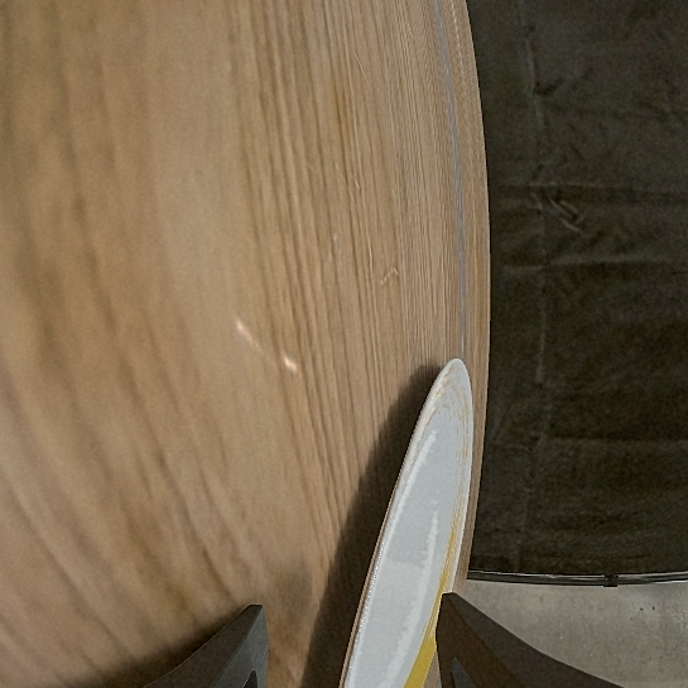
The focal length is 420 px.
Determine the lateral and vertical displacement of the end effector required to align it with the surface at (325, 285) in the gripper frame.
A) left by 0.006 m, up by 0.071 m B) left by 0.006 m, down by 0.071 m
A

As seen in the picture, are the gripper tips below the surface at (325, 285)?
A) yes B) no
A

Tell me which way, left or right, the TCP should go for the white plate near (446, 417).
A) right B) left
A

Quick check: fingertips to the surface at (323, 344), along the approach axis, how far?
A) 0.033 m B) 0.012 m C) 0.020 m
A

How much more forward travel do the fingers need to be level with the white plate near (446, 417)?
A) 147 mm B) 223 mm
A

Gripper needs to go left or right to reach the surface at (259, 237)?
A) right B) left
B

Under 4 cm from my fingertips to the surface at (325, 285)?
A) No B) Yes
A

